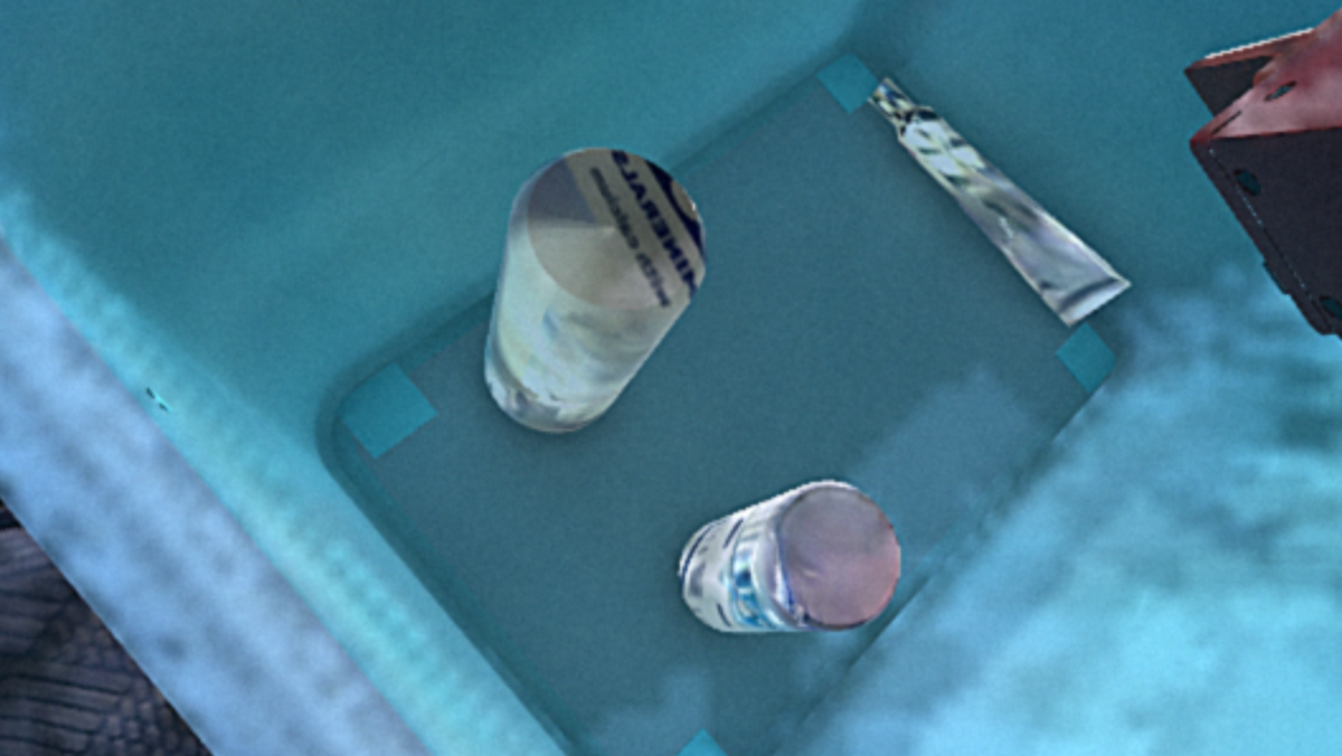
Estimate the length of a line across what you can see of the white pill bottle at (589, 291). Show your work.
Actual span ≈ 4.1 cm
Edge pixels: (500, 275), (684, 309)
Apparent span = √((684 - 500)² + (309 - 275)²) = 187 px
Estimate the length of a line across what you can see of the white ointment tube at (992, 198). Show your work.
Actual span ≈ 11.6 cm
Edge pixels: (878, 84), (1100, 306)
Apparent span = √((1100 - 878)² + (306 - 84)²) = 314 px
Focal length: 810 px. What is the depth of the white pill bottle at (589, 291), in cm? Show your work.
Depth = focal length × actual span / apparent span = 810 × 4.1 / 187 = 17.8 cm
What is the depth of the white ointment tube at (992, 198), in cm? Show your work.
Depth = focal length × actual span / apparent span = 810 × 11.6 / 314 = 29.9 cm
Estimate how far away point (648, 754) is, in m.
0.23
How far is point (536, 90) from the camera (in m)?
0.18
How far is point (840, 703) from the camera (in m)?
0.25
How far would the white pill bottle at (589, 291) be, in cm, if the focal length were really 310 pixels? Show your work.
Depth = focal length × actual span / apparent span = 310 × 4.1 / 187 = 6.8 cm
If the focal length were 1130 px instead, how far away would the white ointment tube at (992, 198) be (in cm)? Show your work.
Depth = focal length × actual span / apparent span = 1130 × 11.6 / 314 = 41.7 cm
